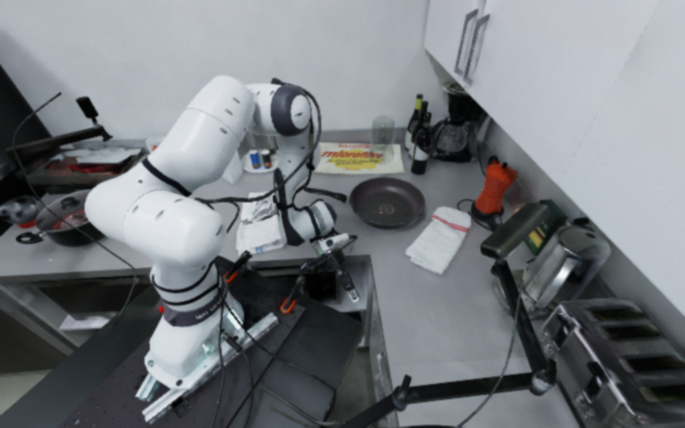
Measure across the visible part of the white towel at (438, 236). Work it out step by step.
True size ≈ 14.3 cm
Endpoints: (426, 228), (458, 249)
Apparent size = √((458 - 426)² + (249 - 228)²) = 38 px
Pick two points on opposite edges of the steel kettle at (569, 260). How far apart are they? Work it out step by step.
True size ≈ 26.6 cm
Endpoints: (536, 306), (593, 229)
Apparent size = √((593 - 536)² + (306 - 229)²) = 96 px
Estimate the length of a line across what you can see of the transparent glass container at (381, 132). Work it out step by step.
True size ≈ 24.1 cm
Endpoints: (380, 164), (383, 114)
Apparent size = √((383 - 380)² + (164 - 114)²) = 50 px
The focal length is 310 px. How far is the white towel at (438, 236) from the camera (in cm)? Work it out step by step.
Depth = focal length × true size / apparent size = 310 × 14.3 / 38 = 116.7 cm
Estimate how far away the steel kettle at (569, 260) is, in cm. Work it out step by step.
Depth = focal length × true size / apparent size = 310 × 26.6 / 96 = 85.9 cm
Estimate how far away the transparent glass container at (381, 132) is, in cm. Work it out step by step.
Depth = focal length × true size / apparent size = 310 × 24.1 / 50 = 149.4 cm
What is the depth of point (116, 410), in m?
0.64
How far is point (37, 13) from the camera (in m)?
1.24
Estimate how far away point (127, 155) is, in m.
1.53
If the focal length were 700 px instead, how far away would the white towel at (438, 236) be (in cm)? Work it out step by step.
Depth = focal length × true size / apparent size = 700 × 14.3 / 38 = 263.4 cm
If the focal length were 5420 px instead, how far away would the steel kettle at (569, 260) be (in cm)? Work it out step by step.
Depth = focal length × true size / apparent size = 5420 × 26.6 / 96 = 1501.8 cm
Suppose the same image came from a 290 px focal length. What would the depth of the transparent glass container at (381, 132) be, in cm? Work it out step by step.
Depth = focal length × true size / apparent size = 290 × 24.1 / 50 = 139.8 cm
